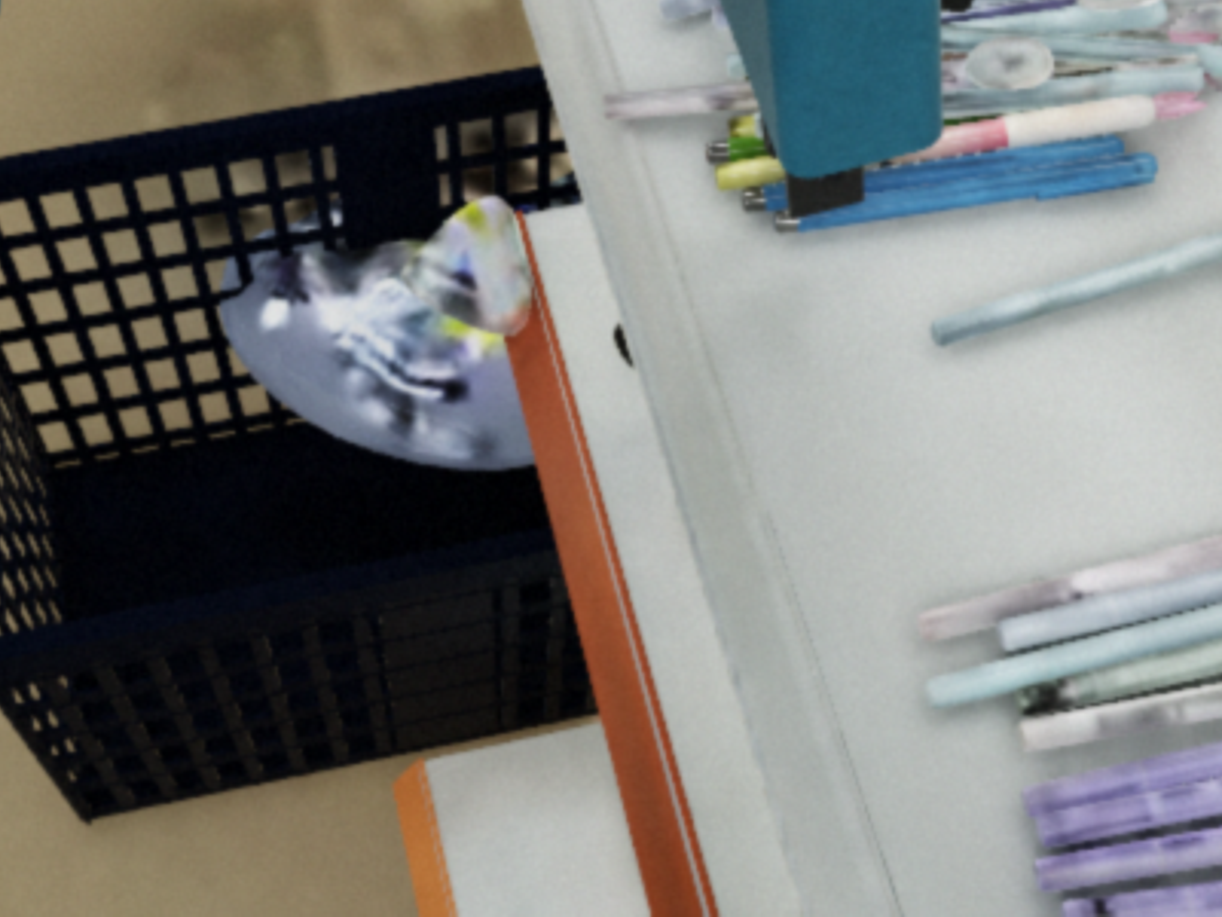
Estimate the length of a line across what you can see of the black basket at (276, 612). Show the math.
Real size ≈ 41.9 cm
Edges: (205, 122), (316, 772)
Size in the image = √((316 − 205)² + (772 − 122)²) = 659 px
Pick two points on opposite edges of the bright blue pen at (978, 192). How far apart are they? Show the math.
Real size ≈ 12.8 cm
Edges: (773, 225), (1157, 165)
Size in the image = √((1157 − 773)² + (225 − 165)²) = 389 px
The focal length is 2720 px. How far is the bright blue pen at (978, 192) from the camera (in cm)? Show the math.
Depth = focal length × real size / size in the image = 2720 × 12.8 / 389 = 89.5 cm
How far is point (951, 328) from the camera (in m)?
0.843
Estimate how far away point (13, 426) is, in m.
1.786
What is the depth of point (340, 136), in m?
1.743
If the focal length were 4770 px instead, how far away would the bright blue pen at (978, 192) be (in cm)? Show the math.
Depth = focal length × real size / size in the image = 4770 × 12.8 / 389 = 157.0 cm
